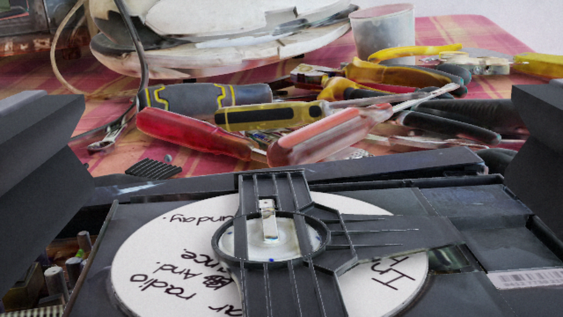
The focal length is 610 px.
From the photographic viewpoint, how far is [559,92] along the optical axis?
0.110 meters

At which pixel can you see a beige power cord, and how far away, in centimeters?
(57, 34), 69.8 centimeters

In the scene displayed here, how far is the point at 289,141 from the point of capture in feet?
1.268

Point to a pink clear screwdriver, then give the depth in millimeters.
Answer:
(347, 120), 411 millimeters

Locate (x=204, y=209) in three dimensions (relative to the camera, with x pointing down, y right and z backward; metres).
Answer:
(0.023, -0.034, -0.274)

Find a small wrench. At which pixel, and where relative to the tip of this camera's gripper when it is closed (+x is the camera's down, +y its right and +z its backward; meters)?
[106,149], offset (0.001, -0.140, -0.345)

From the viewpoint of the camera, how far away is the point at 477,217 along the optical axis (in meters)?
0.264

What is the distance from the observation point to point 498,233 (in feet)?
0.837

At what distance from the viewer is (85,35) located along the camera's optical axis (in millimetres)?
773

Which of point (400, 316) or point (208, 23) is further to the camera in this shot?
point (208, 23)

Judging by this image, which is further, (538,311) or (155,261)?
(155,261)

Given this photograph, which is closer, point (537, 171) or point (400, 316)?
point (537, 171)

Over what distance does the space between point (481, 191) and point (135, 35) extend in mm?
418

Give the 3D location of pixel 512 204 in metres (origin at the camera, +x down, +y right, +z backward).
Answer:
(0.021, 0.104, -0.275)

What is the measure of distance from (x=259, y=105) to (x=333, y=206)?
0.200 meters

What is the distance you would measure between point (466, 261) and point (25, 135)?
0.604 feet

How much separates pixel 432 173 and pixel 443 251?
111 millimetres

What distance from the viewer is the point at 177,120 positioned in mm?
482

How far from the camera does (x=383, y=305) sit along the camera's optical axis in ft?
0.648

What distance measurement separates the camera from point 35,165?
4.13 inches
